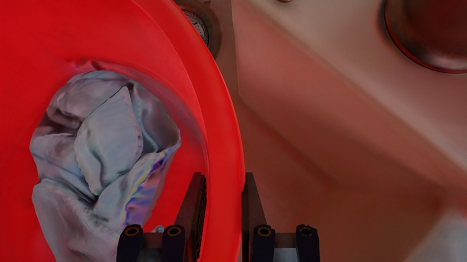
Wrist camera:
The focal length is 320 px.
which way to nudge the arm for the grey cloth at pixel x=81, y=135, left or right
Left.
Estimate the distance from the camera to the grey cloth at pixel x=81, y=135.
0.32 m.
